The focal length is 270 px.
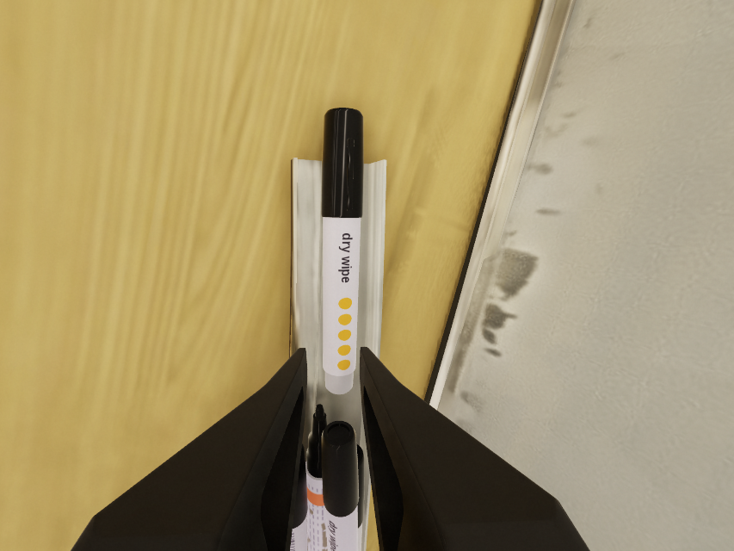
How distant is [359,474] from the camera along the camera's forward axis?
0.490 ft

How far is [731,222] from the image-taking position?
0.094 meters

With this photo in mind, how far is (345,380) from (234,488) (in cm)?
9.7

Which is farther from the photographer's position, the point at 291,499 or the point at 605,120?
the point at 605,120

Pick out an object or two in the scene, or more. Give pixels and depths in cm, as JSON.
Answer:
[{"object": "white marker", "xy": [343, 254], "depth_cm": 11.7}, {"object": "black marker cap", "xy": [348, 137], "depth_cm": 10.5}]

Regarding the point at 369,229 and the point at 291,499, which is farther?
the point at 369,229

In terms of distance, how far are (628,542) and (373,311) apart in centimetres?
12.0

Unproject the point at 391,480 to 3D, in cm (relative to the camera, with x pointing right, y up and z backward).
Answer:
(0.6, -6.1, -8.3)

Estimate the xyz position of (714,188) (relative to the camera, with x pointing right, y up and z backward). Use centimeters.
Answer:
(10.8, 2.8, -9.7)

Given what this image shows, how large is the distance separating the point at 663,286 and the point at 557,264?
33 millimetres

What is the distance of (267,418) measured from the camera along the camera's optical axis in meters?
0.058

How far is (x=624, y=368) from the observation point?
0.358ft

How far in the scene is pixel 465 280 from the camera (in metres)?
0.167

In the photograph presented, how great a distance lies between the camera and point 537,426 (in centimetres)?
12.9

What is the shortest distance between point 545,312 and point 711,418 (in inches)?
2.08

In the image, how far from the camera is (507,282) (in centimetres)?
14.7

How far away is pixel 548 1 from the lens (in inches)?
5.63
